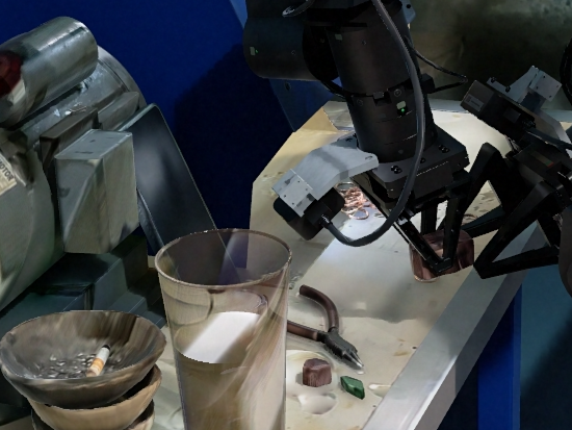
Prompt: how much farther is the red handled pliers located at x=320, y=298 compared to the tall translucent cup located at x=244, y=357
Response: Approx. 0.9 ft

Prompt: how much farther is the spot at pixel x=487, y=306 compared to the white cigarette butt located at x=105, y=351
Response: Approx. 0.6 ft

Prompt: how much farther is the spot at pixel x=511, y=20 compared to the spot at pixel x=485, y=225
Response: Approx. 1.5 ft

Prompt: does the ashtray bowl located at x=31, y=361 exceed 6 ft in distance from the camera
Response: No

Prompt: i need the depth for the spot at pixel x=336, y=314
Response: Approx. 4.3 ft

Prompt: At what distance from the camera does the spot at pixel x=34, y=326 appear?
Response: Approx. 3.8 ft

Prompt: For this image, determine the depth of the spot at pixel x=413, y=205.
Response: Approx. 4.0 ft

